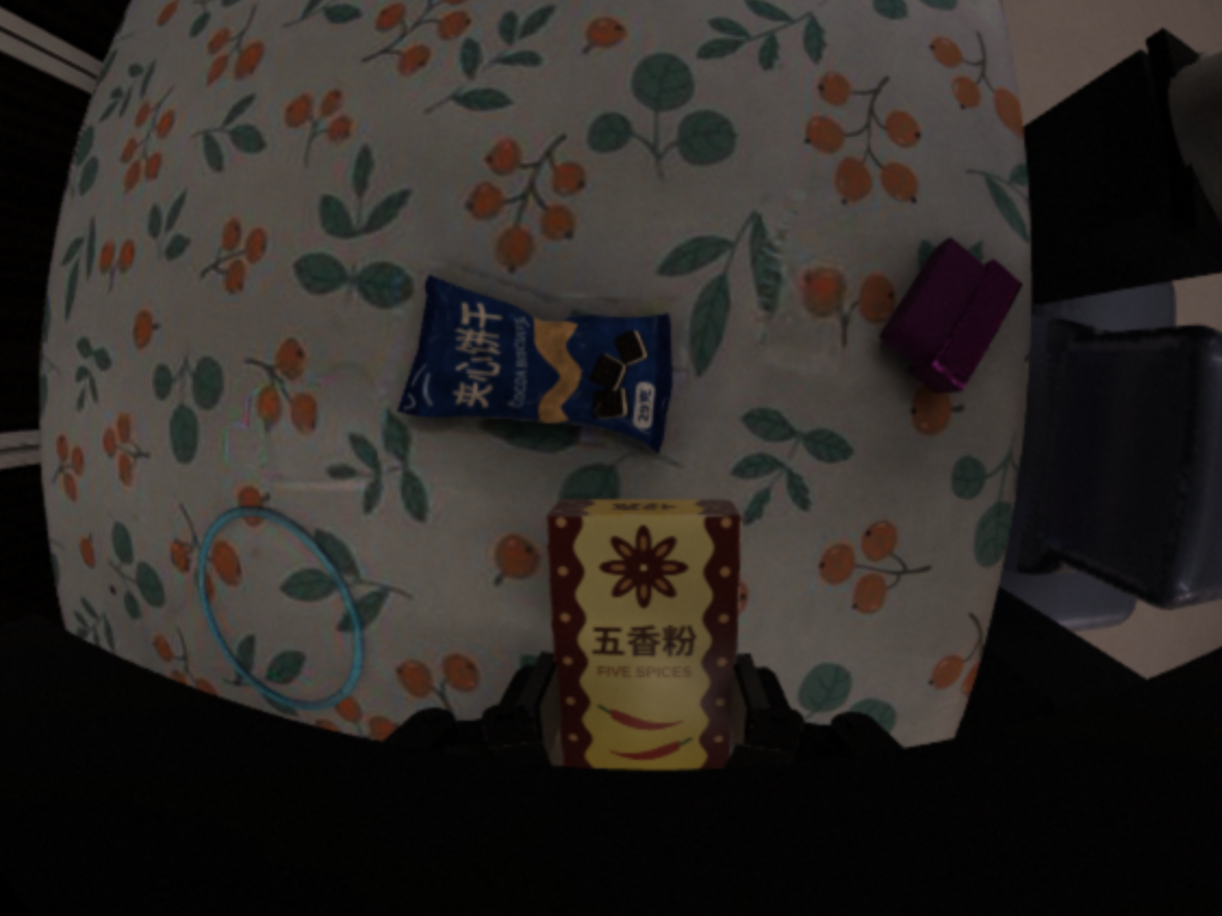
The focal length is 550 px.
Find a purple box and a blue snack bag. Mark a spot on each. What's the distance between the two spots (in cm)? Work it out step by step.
Purple box: at (947, 326), depth ≈ 22.3 cm
Blue snack bag: at (508, 357), depth ≈ 22.8 cm
Offset in the image plane ≈ 19.3 cm
Depth offset = 22.8 - 22.3 = 0.5 cm
Straight-line distance = √(offset in the image plane² + depth offset²) = √(19.3² + 0.5²) = 19.3 cm
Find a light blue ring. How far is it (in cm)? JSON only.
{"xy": [324, 556], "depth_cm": 25.2}
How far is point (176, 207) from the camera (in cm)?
24.5
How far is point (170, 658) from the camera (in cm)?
26.2
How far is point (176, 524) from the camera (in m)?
0.257
